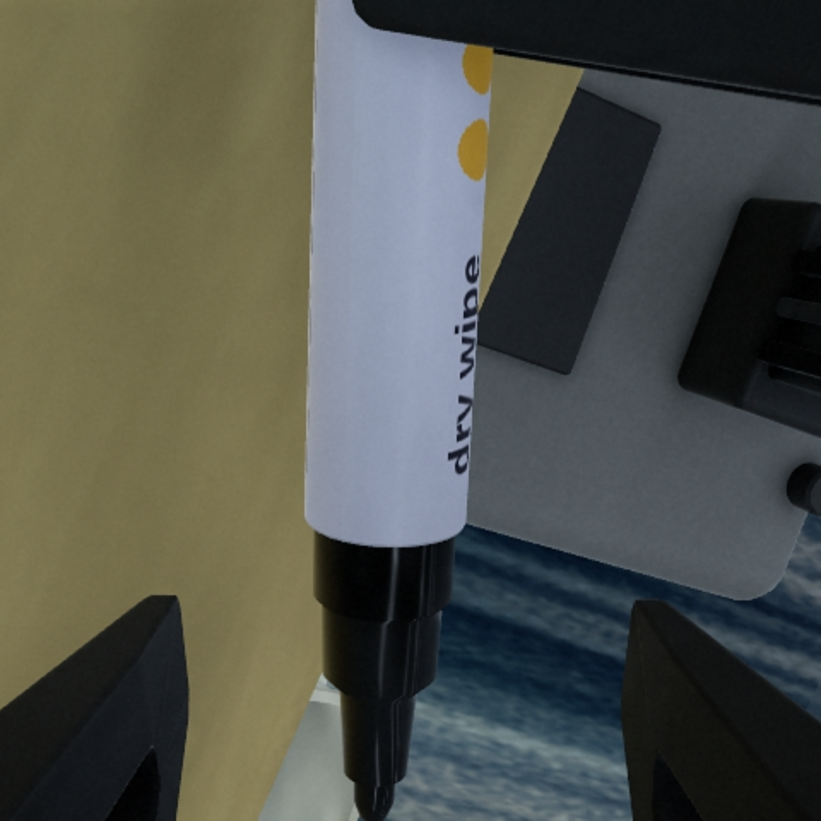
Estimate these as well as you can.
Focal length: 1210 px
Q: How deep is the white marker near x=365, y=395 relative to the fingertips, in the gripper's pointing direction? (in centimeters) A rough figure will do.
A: 1
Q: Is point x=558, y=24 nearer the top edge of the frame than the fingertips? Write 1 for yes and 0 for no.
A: 1
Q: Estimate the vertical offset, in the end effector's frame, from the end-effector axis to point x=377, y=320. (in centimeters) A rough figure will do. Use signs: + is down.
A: -3
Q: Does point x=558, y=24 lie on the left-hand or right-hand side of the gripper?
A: right
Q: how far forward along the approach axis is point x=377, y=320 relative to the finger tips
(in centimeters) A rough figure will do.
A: 1
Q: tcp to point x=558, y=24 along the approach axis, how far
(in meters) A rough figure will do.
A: 0.01
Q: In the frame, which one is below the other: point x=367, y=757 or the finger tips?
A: point x=367, y=757
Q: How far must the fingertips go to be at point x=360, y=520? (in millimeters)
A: 13
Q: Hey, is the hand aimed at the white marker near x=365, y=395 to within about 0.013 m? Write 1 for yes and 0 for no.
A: 0
